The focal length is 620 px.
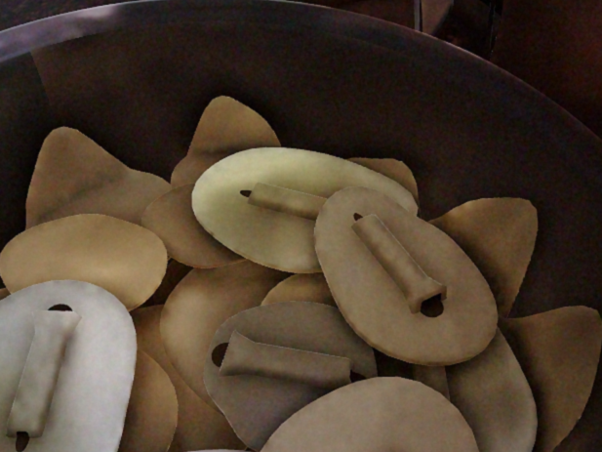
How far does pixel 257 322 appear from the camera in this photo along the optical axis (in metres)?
0.21

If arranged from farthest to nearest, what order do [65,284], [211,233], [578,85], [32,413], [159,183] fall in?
[578,85] → [159,183] → [211,233] → [65,284] → [32,413]

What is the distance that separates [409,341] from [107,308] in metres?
0.10

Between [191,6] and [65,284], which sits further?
[191,6]

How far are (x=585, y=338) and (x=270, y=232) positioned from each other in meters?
0.12

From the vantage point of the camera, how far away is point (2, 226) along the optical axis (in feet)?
0.80

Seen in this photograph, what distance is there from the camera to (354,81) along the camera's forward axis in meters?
0.26

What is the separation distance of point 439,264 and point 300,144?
9.1 cm

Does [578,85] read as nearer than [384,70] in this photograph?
No

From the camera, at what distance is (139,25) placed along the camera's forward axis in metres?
0.24

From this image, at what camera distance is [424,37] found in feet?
0.79

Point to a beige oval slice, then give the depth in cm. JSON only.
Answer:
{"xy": [382, 290], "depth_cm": 21.1}

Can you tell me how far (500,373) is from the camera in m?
0.20

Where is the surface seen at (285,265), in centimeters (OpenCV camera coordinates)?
(-0.6, 1.4, 22.7)

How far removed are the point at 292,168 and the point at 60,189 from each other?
0.311 feet

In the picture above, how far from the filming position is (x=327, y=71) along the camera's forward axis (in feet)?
0.84

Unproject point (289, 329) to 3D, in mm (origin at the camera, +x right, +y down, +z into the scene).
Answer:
(-4, 35, 207)

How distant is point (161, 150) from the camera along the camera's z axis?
0.903 feet
